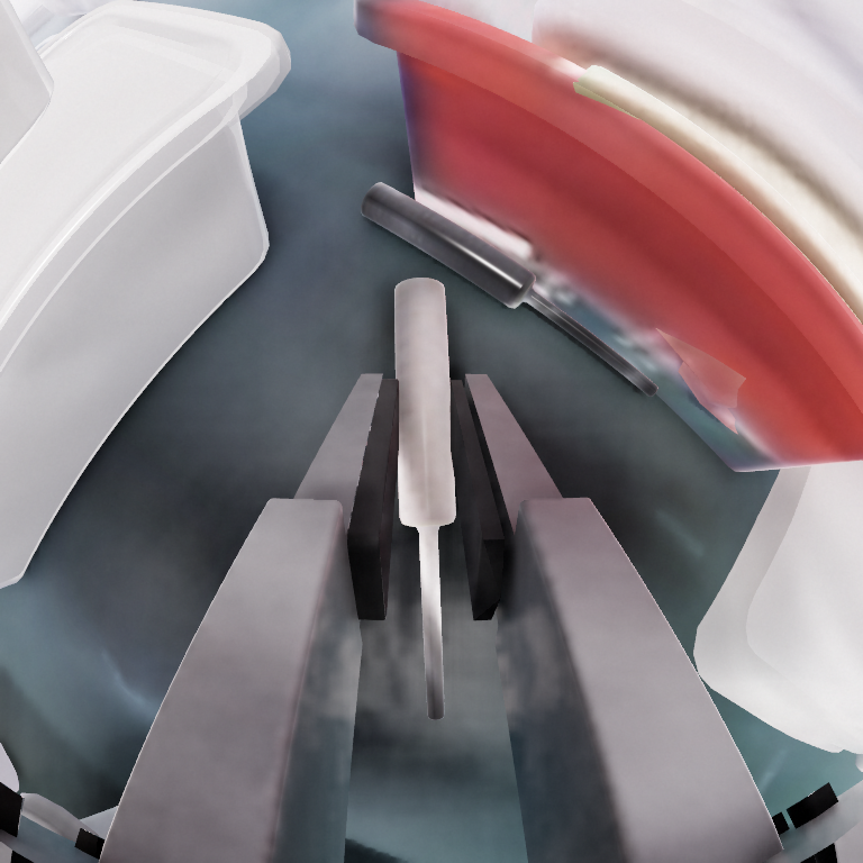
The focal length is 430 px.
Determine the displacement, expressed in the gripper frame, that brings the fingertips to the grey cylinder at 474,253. 0.5 in right; 1.1 in up; 1.1 in forward
